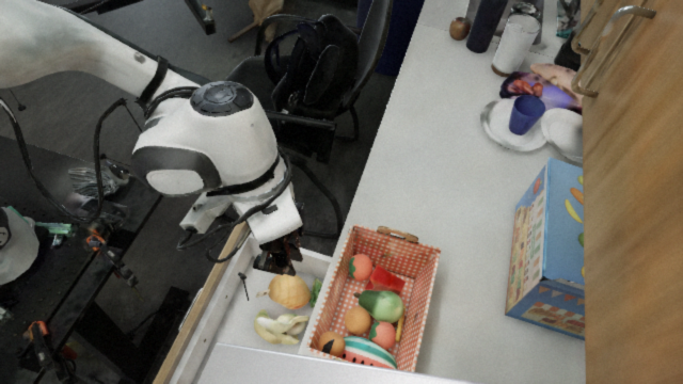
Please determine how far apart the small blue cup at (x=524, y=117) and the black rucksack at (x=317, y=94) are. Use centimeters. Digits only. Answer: 65.1
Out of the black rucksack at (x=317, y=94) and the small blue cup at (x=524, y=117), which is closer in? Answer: small blue cup
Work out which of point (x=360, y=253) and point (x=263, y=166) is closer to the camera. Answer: point (x=263, y=166)
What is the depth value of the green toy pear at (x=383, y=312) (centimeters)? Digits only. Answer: 84.1
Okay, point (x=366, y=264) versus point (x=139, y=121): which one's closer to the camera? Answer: point (x=366, y=264)
